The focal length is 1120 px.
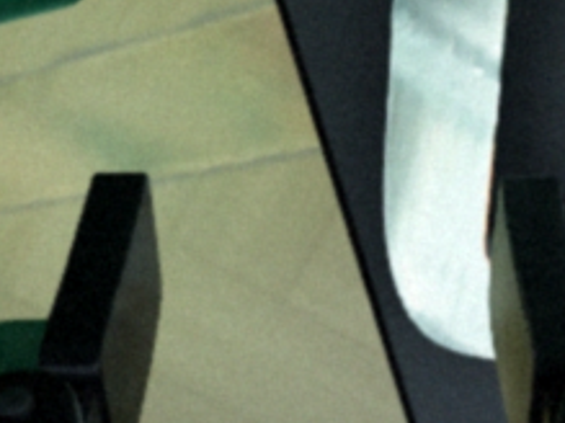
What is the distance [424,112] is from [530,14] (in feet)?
0.11

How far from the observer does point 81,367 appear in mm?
122

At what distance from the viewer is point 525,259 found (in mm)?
132

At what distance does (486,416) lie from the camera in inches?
9.46

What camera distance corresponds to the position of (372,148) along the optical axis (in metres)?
0.23

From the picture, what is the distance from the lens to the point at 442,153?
206 millimetres

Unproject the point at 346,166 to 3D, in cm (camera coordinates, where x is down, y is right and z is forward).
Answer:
(-0.9, 1.3, 23.1)

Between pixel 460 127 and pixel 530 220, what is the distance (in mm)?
68

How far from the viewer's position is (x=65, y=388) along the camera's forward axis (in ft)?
0.38

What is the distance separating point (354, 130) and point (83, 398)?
119mm

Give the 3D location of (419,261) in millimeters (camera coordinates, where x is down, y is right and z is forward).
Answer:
(9, 26, 212)

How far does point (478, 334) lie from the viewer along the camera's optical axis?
0.21 metres

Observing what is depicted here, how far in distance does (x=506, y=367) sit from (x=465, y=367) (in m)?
0.10

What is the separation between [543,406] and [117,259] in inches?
2.04

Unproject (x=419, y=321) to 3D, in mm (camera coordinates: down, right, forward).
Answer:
(21, 26, 215)

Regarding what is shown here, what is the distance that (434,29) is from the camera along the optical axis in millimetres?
200

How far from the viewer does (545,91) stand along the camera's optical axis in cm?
22.0
